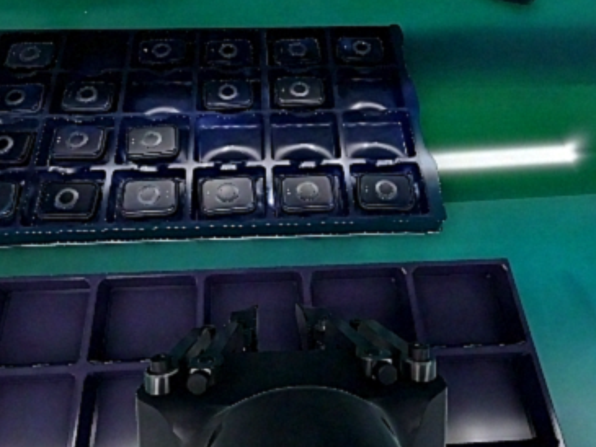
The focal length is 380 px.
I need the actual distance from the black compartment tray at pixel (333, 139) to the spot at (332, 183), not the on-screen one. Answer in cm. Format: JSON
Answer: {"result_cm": 6}
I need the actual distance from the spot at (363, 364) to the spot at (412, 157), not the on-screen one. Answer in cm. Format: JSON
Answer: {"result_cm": 29}
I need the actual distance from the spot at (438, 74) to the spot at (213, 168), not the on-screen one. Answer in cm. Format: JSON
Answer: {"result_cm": 28}
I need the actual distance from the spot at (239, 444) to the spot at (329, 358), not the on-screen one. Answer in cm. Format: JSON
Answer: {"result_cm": 6}
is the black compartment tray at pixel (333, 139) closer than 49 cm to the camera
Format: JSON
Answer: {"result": true}
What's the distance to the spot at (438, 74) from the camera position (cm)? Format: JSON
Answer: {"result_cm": 45}
